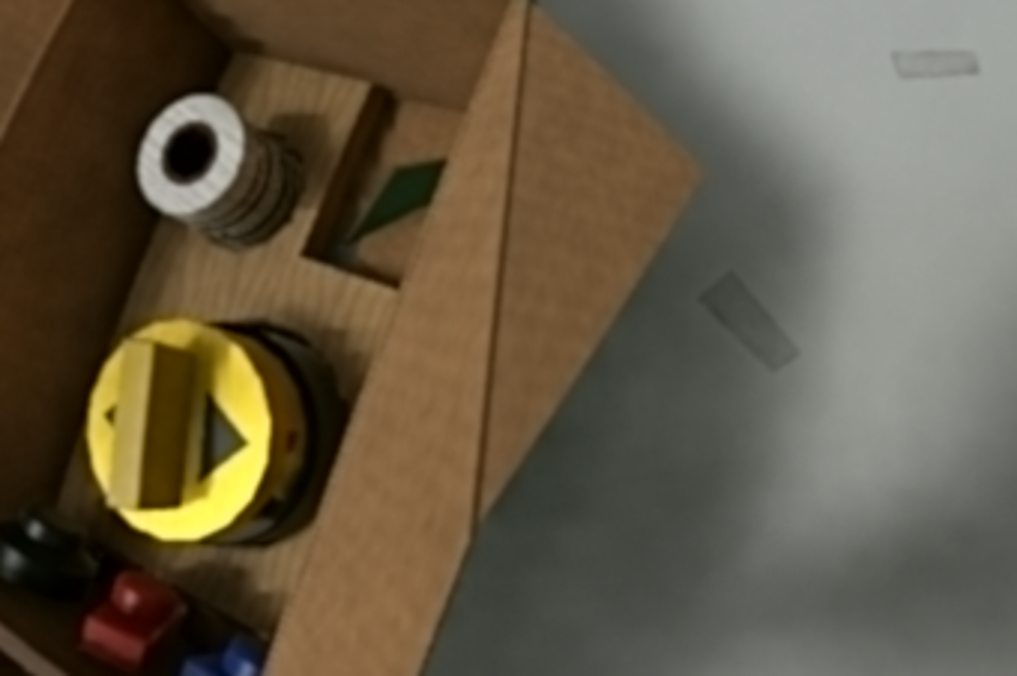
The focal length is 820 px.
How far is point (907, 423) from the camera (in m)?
0.21
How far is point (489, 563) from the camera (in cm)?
21.7
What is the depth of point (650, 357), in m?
0.23
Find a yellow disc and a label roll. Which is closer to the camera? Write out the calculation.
Yellow disc: at (177, 420), depth ≈ 18.1 cm
Label roll: at (180, 166), depth ≈ 21.8 cm
Compare the depths: 18.1 < 21.8
Closer to the camera: yellow disc
